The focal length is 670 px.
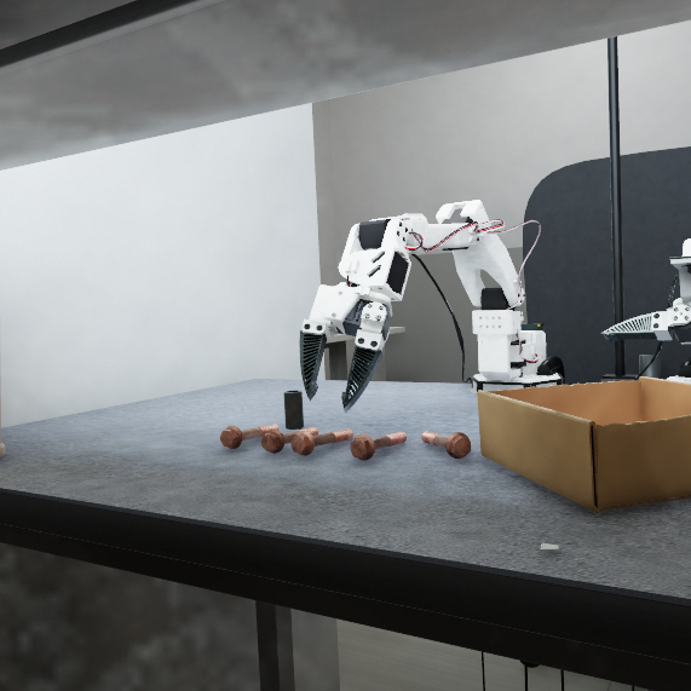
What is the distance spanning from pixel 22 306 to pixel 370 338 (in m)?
0.45

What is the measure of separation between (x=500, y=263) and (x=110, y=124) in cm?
47.1

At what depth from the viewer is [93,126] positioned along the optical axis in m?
0.39

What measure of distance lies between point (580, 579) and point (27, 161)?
0.43 meters

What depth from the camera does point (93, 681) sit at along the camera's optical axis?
0.86 meters

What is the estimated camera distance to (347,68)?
0.994 ft

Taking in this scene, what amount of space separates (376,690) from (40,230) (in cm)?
123.0

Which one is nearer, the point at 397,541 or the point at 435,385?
the point at 397,541

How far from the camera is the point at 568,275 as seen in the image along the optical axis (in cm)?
127.1

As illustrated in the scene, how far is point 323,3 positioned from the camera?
236 millimetres

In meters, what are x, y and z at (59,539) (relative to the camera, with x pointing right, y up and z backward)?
(-0.225, -0.153, -0.545)

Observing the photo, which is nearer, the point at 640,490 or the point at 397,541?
the point at 397,541

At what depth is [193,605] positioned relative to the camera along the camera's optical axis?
1.01 meters

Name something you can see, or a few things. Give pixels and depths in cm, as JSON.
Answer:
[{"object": "brown cardboard box", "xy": [569, 425], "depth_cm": 37.7}]

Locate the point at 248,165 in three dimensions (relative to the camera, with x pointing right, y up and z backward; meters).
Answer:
(-0.158, 0.301, -1.122)

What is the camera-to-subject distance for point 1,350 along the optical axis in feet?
2.50

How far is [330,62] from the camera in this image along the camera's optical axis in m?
0.29

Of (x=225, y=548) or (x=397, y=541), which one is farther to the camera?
(x=225, y=548)
